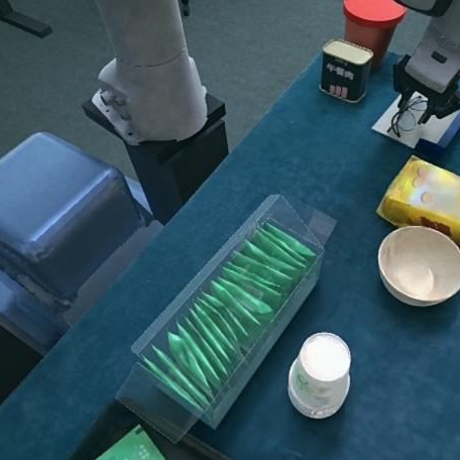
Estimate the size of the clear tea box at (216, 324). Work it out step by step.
True size ≈ 31.9 cm
Edge pixels: (148, 423), (302, 201)
Size in the image = √((302 - 148)² + (423 - 201)²) = 270 px
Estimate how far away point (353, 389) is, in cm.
55.5
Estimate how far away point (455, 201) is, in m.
0.649
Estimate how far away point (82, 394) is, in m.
0.548
